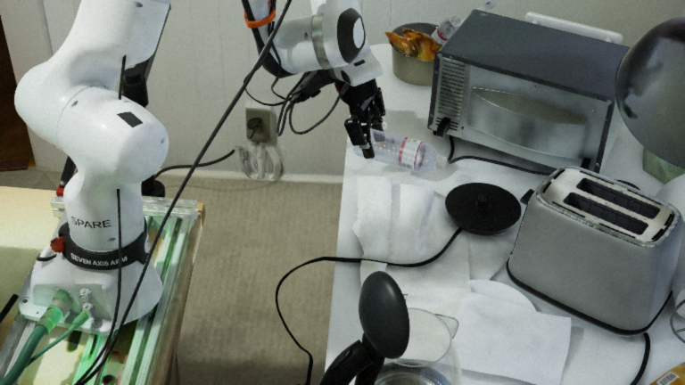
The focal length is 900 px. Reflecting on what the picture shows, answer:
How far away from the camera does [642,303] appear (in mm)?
1415

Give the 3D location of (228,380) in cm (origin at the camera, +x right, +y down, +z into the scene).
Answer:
(-29.3, 48.3, 232.8)

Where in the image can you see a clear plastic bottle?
(392, 143)

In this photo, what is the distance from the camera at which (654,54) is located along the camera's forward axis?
1.001m

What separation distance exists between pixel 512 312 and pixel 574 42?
635 millimetres

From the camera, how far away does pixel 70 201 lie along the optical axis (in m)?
1.296

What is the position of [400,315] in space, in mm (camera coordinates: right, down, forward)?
(72, 152, 1121)

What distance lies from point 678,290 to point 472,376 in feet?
1.240

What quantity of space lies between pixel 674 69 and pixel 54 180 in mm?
2374

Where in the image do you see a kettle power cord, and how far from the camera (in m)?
[309,378], 1.752 m

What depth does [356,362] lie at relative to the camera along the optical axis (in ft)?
3.882

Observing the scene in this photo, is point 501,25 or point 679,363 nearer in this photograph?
point 679,363

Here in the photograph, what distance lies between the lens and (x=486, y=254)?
1.615 m

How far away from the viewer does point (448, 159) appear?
1830 mm

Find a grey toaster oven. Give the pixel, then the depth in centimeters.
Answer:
(556, 118), 171.2 centimeters

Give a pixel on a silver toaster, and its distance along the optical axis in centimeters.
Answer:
(581, 225), 140.9 centimeters

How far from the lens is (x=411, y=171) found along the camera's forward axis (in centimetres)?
180.7

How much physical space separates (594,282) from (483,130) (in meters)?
0.470

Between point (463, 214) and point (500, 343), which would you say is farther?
point (463, 214)

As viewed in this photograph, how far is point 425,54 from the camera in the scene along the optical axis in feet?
6.474

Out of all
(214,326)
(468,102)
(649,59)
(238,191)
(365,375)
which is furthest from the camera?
(238,191)
